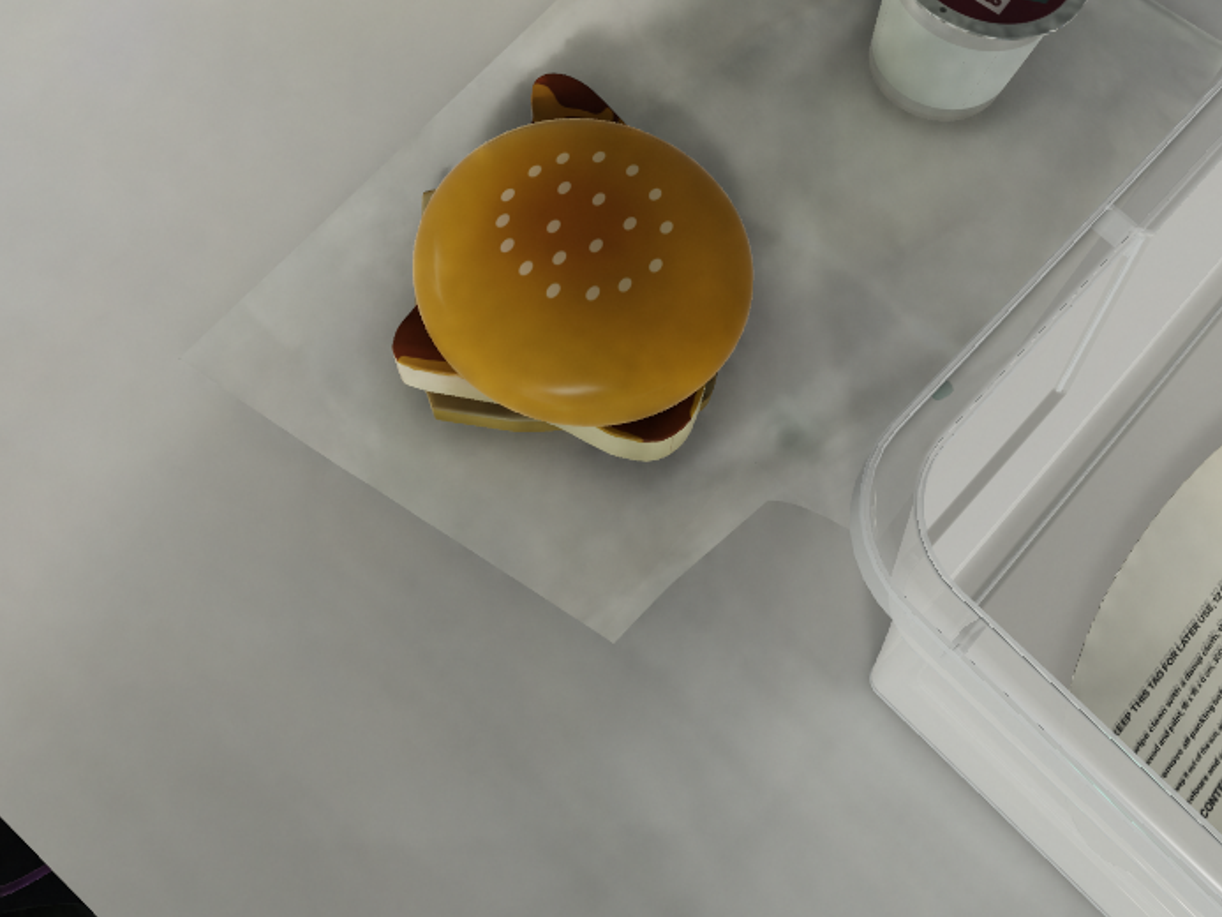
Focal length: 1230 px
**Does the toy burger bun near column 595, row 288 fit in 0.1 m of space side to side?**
yes

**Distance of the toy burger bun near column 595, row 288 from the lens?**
0.247 m

